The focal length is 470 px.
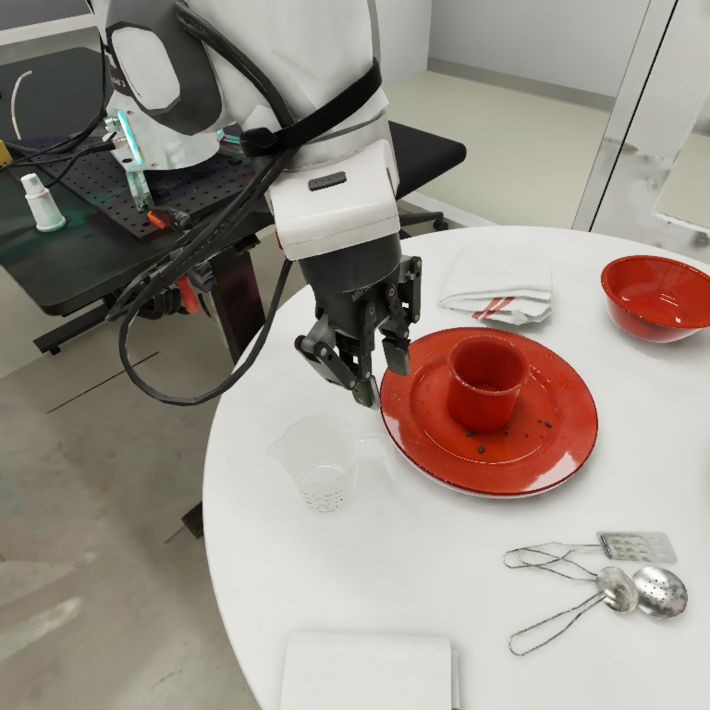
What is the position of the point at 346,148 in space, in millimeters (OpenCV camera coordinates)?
(-5, -114, 262)

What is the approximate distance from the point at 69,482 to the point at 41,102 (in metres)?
1.007

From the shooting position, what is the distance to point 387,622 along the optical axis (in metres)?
0.444

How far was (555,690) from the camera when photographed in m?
0.404

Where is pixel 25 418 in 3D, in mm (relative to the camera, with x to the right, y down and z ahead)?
(-1075, 207, 1543)

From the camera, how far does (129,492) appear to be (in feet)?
4.429

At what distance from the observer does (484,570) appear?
1.553ft

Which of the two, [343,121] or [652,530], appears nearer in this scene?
[343,121]

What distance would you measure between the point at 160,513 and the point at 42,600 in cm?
31.7

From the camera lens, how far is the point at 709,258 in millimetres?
1564

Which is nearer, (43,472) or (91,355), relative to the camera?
(43,472)

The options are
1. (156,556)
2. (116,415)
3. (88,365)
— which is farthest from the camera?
(88,365)

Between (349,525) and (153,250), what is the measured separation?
46.6cm

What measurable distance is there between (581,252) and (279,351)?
0.562 meters

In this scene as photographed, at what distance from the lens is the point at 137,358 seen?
1719 millimetres

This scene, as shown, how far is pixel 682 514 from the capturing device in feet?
1.664

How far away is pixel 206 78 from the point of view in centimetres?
26.2
